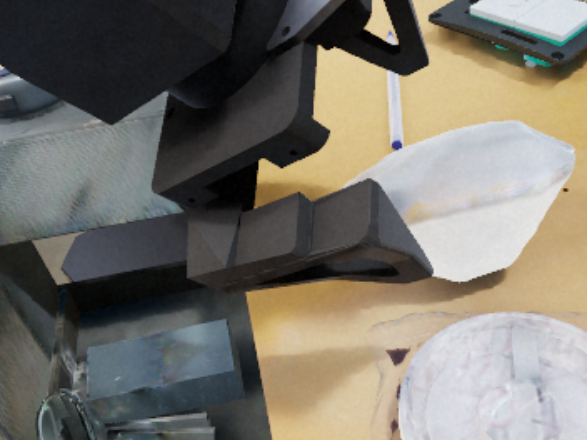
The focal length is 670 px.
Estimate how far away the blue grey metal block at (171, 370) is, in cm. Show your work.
Actual span ≈ 13.9 cm
Endpoints: (86, 389), (238, 357)
Span in pixels = √((238 − 86)² + (389 − 357)²) = 155 px
Depth = focal length × actual span ÷ span in pixels = 670 × 13.9 ÷ 155 = 60.1 cm
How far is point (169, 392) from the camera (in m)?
0.621
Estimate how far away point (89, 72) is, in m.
0.175
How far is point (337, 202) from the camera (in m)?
0.195
